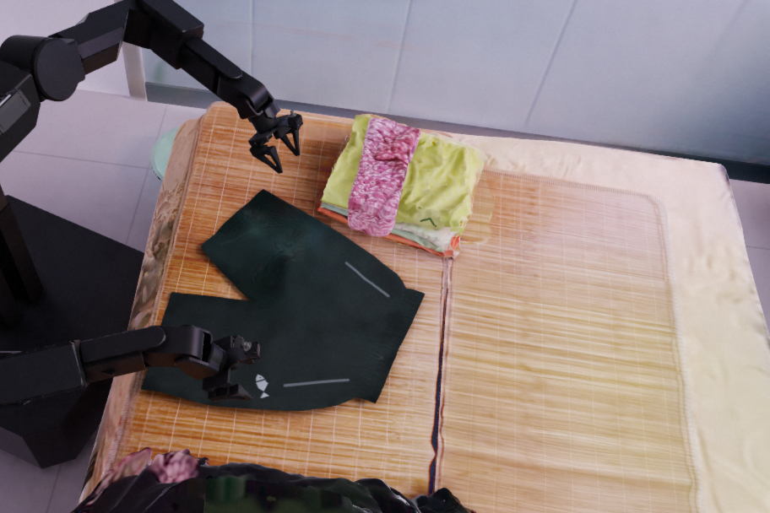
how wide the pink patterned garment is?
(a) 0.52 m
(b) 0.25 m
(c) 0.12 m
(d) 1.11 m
c
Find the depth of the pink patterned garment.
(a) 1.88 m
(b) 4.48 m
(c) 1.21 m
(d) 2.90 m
a
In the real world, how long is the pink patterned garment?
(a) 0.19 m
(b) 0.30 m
b
